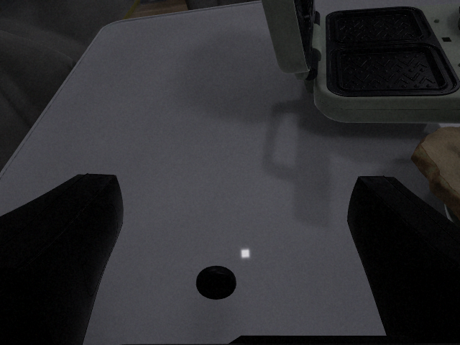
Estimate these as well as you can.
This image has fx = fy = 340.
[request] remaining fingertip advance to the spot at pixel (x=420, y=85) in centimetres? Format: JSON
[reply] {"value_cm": 27.6}
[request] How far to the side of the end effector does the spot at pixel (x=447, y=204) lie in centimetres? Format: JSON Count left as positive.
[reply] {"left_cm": -17.4}
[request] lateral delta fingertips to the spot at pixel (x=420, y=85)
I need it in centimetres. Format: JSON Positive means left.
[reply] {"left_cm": -20.4}
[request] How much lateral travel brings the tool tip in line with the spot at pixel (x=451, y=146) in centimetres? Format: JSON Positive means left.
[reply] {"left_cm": -19.4}
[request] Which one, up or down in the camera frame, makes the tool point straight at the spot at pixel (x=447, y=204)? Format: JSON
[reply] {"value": "down"}
